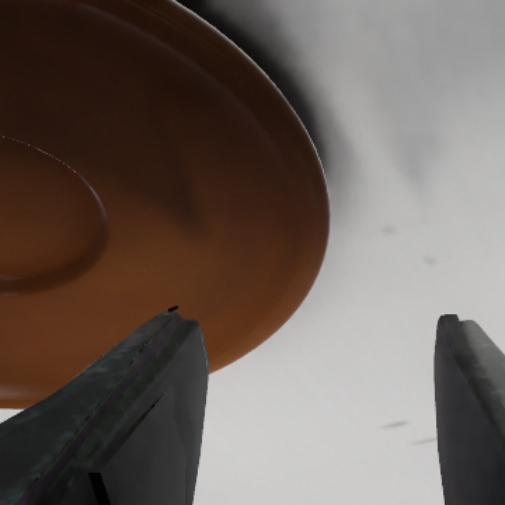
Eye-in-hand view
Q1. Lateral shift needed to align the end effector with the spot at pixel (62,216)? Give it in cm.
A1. Probably 4.2 centimeters left.

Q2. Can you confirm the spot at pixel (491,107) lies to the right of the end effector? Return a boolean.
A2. true

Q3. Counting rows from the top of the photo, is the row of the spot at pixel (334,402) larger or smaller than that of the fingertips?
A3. The row number is larger for the spot at pixel (334,402).

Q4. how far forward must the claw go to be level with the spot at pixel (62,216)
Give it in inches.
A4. 1.0 inches.

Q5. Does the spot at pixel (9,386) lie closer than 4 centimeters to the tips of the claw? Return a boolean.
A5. false

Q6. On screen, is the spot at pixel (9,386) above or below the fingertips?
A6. The spot at pixel (9,386) appears below the fingertips in the image.

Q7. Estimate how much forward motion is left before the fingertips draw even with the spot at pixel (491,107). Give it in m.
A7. Around 0.031 meters to go.

